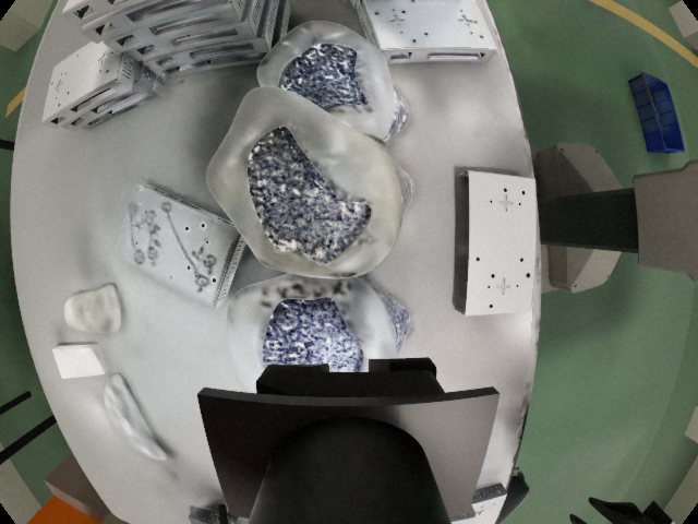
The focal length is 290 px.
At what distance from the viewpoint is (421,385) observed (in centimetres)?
9.6

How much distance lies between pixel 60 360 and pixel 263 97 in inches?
18.10

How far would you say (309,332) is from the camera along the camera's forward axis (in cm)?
22.8

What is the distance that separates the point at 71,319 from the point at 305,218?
364 mm

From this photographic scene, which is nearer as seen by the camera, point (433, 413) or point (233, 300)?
point (433, 413)

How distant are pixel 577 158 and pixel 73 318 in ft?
3.951

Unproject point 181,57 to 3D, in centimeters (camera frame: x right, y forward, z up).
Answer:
(-16.8, 20.8, 20.5)

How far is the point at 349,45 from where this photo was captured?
0.220m

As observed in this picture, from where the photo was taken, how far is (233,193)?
191mm

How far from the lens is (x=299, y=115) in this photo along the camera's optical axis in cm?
18.3

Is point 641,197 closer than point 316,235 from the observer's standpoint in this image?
No

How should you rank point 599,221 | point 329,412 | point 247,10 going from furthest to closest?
point 599,221 > point 247,10 > point 329,412

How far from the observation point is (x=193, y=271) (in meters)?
0.247

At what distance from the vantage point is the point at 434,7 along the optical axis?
223mm

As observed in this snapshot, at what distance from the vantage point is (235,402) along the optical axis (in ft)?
0.269

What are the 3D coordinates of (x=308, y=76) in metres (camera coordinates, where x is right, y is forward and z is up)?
(-0.038, 0.235, 0.174)
